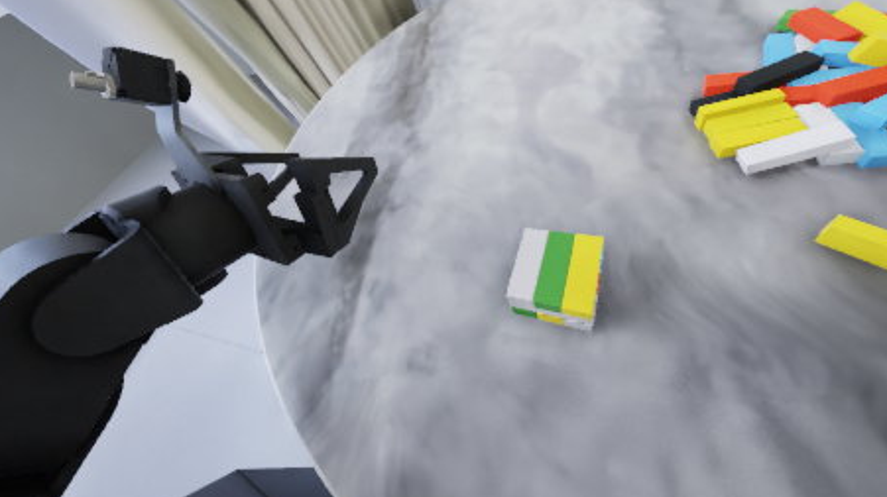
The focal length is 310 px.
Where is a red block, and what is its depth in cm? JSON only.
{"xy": [868, 89], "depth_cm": 20.7}
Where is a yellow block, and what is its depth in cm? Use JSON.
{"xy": [587, 283], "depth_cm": 18.1}
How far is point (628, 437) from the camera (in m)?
0.16
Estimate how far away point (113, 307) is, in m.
0.15
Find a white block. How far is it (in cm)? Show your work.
Pixel: (526, 256)
Edges: (519, 304), (534, 229)
Size in pixels = √((534 - 519)² + (304 - 229)²) = 76 px
Real size ≈ 5.2 cm
Depth = focal length · real size / size in pixels = 310 · 5.2 / 76 = 21.2 cm
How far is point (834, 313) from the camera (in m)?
0.16
